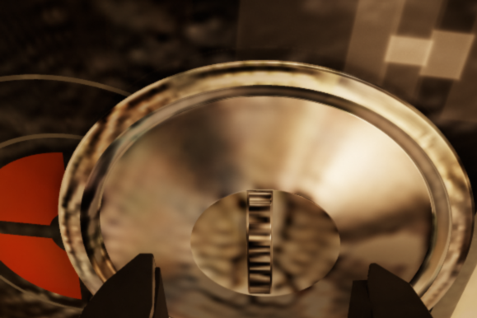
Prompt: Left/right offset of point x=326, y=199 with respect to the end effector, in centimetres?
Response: 1.6 centimetres right.

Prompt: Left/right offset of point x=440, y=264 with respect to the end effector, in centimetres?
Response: 4.6 centimetres right.

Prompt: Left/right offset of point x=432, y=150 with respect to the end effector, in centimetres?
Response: 3.7 centimetres right.

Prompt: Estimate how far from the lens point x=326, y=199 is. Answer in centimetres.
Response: Approximately 12.6 centimetres.

